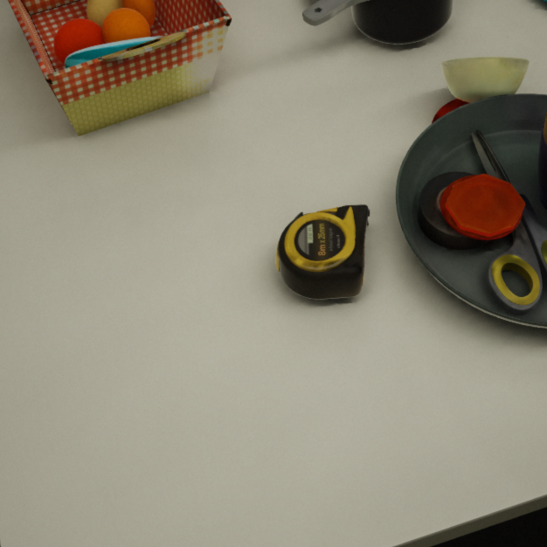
What's the z-distance of the utensil seen at x=537, y=239 from the camera? 73.8 cm
Let me know the depth of the orange-red disc seen at x=448, y=188. 75.6 cm
Work out how far the pale yellow-green container seen at x=498, y=75 is from the camera's viewpoint. 79.2 cm
